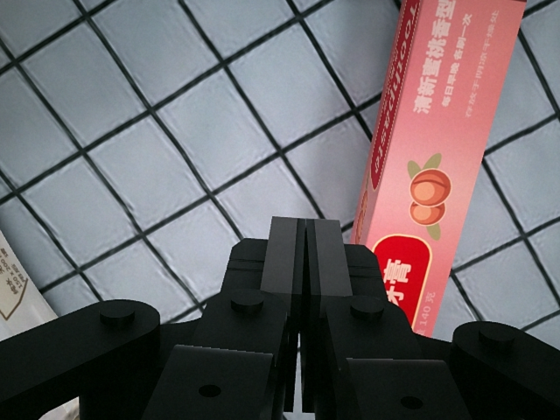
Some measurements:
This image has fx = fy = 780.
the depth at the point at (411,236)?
0.325 m
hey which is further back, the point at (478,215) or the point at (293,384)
the point at (478,215)
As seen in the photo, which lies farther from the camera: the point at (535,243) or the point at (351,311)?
the point at (535,243)
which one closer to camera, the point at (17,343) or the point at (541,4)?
the point at (17,343)
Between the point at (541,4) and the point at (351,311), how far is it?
0.256 m
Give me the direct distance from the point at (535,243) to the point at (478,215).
0.032 m
